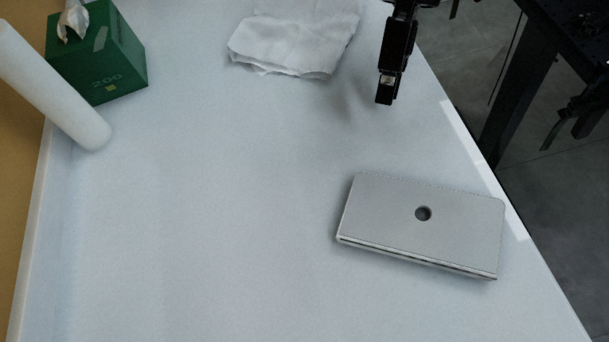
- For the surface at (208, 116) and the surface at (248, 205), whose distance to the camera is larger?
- My answer is the surface at (208, 116).
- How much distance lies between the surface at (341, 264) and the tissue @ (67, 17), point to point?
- It's about 21.7 inches.
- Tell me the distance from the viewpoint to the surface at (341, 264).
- Somewhere near 18.0 inches.
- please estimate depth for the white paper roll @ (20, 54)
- Around 18.5 inches.
